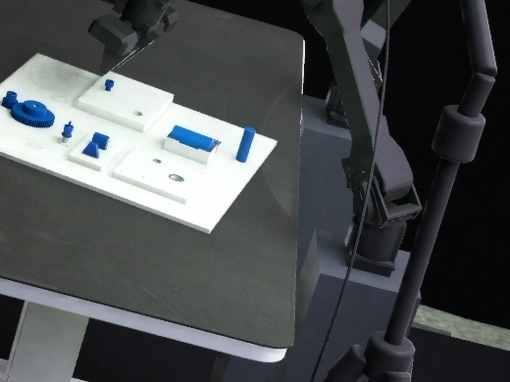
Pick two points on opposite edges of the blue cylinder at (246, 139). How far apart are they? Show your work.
Real size ≈ 5.1 cm
Edge pixels: (240, 161), (250, 127)
Apparent size = √((250 − 240)² + (161 − 127)²) = 35 px
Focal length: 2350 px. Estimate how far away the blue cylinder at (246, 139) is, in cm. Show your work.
Distance from the camera = focal length × real size / apparent size = 2350 × 5.1 / 35 = 342.4 cm
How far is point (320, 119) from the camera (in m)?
3.604
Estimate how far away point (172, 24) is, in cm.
340.5
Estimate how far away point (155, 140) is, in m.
3.327
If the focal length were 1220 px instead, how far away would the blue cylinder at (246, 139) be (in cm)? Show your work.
Distance from the camera = focal length × real size / apparent size = 1220 × 5.1 / 35 = 177.8 cm
